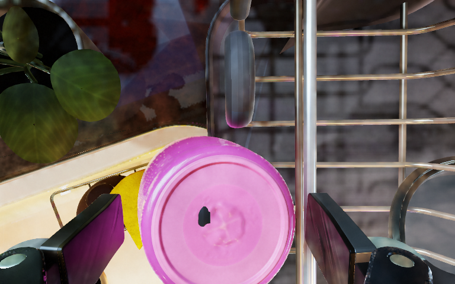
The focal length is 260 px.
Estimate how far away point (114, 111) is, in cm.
23.3
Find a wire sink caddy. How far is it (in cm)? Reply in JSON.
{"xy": [51, 202], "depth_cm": 31.1}
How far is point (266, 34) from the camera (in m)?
0.179
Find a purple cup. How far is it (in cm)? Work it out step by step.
Location: (249, 190)
Edge pixels: (137, 209), (294, 209)
Span in the image = 294 - 137 = 157 px
Real span ~ 5.8 cm
Distance from the camera = focal length * real span / span in the image = 260 * 5.8 / 157 = 9.6 cm
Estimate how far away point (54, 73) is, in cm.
13.6
